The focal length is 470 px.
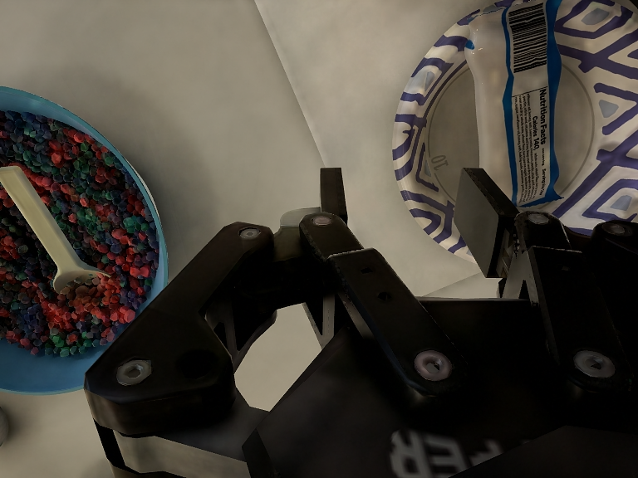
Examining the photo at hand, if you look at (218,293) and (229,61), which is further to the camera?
(229,61)

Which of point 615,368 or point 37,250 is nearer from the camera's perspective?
point 615,368

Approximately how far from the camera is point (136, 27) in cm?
28.4

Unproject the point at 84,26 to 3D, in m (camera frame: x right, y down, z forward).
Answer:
(-0.141, -0.128, 0.284)

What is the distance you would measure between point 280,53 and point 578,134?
18.8 cm

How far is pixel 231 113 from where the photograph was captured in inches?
11.67

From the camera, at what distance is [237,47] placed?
0.285 m

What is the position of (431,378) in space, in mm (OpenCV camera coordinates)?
(17, 21, 72)

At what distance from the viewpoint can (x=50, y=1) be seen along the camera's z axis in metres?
0.281

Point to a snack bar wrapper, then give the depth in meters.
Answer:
(527, 69), 0.245 meters

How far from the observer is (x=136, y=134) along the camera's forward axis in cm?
30.2

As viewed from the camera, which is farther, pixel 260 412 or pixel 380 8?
pixel 380 8

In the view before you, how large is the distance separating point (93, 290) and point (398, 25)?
24.8 centimetres

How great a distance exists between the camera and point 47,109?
245 millimetres

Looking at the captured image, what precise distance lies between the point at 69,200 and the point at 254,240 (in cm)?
21.6

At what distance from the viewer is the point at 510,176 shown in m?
0.277

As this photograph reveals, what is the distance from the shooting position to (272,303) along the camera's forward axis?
0.402 ft

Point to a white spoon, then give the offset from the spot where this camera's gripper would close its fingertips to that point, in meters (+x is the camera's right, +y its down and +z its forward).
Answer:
(56, 250), offset (-0.164, 0.023, 0.076)

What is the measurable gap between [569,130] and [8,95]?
31.3 centimetres
